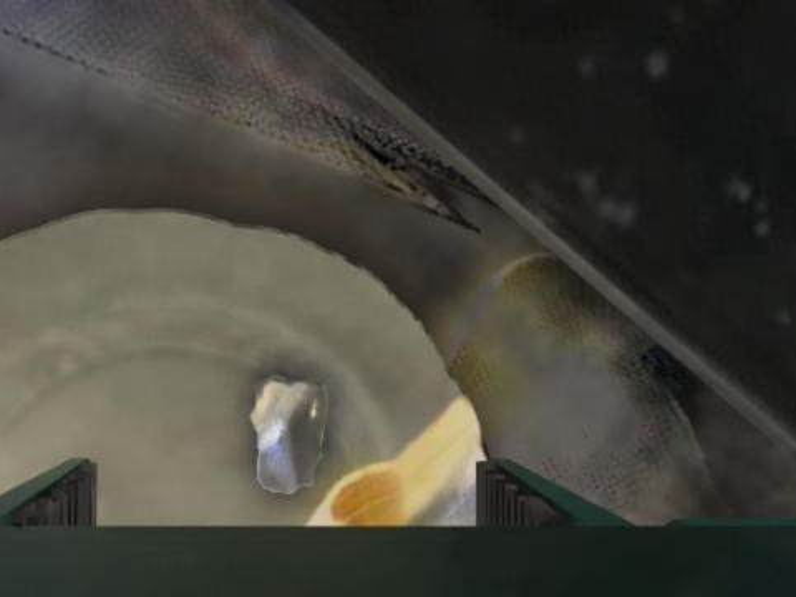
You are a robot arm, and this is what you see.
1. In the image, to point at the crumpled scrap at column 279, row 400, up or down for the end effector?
Up.
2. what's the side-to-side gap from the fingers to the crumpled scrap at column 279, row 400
Left: 0.004 metres.
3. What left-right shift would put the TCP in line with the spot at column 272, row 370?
Left: 0.006 metres.
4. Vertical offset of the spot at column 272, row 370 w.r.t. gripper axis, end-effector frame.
Up: 0.024 metres.
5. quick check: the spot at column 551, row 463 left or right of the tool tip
Right.
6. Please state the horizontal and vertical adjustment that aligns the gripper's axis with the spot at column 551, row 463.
Right: 0.106 metres; down: 0.016 metres.
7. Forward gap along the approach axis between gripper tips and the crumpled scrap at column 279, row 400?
0.099 metres.
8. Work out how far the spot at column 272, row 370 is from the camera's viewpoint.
0.270 metres.
